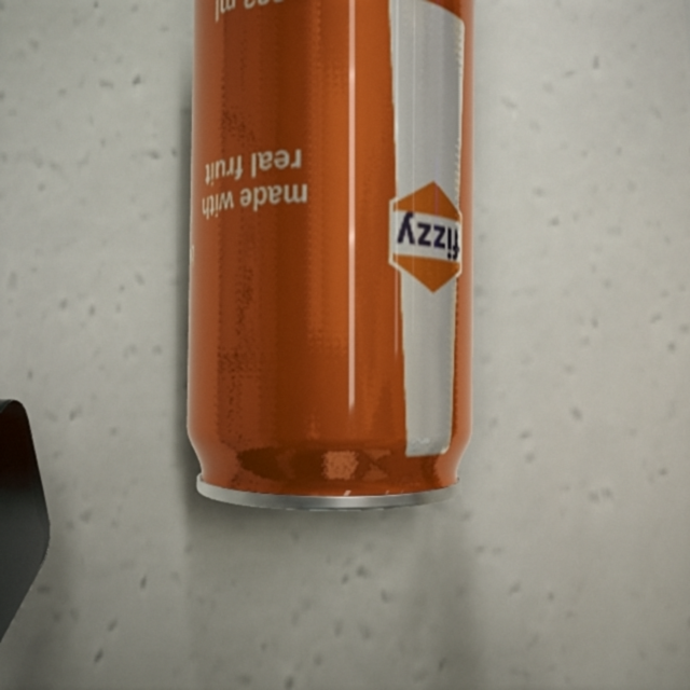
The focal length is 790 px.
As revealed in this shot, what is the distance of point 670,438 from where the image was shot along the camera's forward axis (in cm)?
19.2

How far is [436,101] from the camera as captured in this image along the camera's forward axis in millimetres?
142

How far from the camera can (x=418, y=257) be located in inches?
5.48

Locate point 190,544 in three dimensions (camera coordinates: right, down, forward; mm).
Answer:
(-37, 48, 190)

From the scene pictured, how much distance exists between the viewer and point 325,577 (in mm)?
190

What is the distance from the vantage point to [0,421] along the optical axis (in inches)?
3.46

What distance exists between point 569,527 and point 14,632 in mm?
136

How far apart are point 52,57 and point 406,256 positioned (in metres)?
0.113

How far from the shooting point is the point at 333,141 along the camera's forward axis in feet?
0.443

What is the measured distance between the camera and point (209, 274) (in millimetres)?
145

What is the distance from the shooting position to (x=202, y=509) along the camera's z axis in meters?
0.191

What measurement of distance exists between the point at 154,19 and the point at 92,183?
0.043 metres

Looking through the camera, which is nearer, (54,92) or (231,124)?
(231,124)

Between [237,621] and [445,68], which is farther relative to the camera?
[237,621]

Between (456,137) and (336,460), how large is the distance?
63 mm

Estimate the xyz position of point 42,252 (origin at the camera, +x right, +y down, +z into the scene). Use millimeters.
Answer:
(-73, -22, 192)

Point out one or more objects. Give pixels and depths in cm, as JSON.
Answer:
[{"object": "orange can", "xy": [283, 132], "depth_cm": 13.6}]
